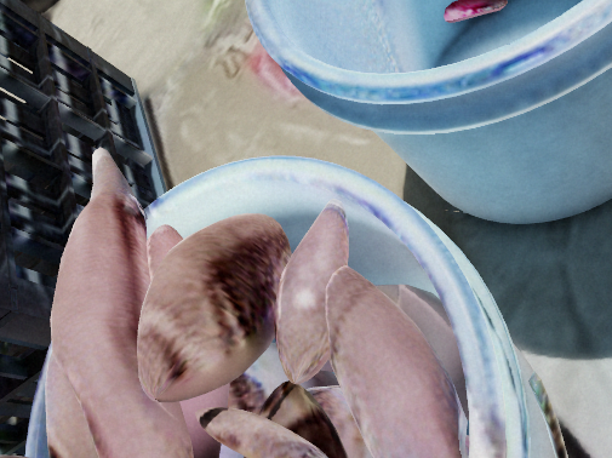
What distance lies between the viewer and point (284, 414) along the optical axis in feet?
0.707

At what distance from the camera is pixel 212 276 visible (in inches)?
7.89

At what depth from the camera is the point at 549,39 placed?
21.9cm

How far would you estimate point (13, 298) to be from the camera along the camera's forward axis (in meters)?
0.355

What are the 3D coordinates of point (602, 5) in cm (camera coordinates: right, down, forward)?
(9.6, -7.2, 21.4)

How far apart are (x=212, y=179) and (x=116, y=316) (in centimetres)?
8.4

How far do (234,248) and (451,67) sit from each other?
0.102 metres

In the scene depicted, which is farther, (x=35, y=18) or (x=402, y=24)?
(x=35, y=18)

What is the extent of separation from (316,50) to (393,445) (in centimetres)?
22.2

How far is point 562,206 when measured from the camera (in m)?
0.373

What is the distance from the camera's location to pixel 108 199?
271mm

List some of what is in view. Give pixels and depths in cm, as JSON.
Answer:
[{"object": "sweet potato", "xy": [192, 320], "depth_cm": 19.2}]

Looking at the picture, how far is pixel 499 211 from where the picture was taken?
386 millimetres

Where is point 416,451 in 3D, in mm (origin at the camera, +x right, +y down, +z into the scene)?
(31, 63, 183)

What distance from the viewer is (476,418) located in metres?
0.188

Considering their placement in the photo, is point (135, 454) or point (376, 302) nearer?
point (135, 454)

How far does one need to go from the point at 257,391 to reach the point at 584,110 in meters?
0.200

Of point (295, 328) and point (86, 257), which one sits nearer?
point (295, 328)
